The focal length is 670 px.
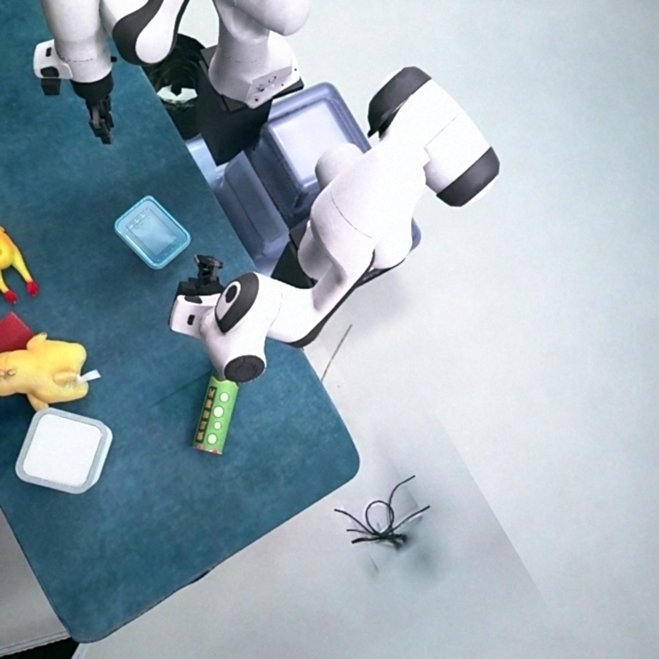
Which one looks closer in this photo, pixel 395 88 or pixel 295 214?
pixel 395 88

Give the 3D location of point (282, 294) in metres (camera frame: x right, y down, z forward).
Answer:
(-0.078, -0.058, 1.111)

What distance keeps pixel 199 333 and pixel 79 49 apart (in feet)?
1.700

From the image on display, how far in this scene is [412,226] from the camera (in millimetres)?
2057

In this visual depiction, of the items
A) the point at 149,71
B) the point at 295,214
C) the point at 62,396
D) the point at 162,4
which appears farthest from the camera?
the point at 149,71

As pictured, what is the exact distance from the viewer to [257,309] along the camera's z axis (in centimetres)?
108.2

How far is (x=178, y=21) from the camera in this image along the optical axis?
1.100 metres

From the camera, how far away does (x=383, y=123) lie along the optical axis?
36.95 inches

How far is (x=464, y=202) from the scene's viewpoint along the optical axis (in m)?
0.968

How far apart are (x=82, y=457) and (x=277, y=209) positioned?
2.715 feet

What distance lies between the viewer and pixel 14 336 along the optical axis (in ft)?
4.721

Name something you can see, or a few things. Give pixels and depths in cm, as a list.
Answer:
- yellow plush toy (47, 383): 135.2 cm
- yellow rubber chicken (9, 250): 142.6 cm
- green can (220, 407): 144.4 cm
- white trash bin (49, 453): 126.1 cm
- teal lid (151, 226): 148.8 cm

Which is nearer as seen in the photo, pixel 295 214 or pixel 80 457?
pixel 80 457

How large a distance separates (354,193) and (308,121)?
0.796 m

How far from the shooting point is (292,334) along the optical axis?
1.139 metres

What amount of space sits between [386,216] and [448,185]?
0.104 meters

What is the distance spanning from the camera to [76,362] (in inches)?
55.03

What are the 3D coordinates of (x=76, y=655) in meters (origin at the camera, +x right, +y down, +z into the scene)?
(-0.579, 0.748, 1.535)
